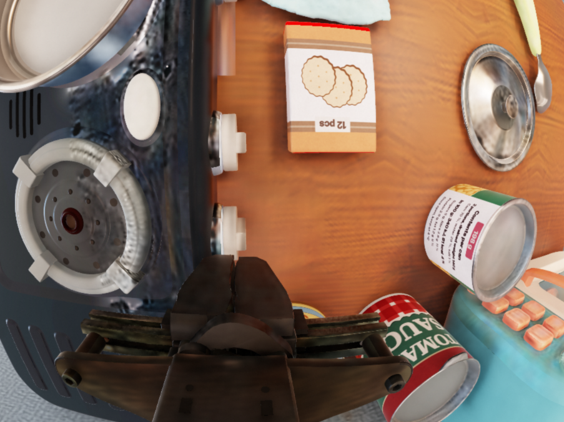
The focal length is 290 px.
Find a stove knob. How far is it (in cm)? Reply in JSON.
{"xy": [228, 132], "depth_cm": 13.1}
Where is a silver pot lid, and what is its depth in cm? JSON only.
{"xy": [488, 121], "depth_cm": 15.5}
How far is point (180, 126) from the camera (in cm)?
11.9
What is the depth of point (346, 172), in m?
0.166
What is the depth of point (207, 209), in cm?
13.3
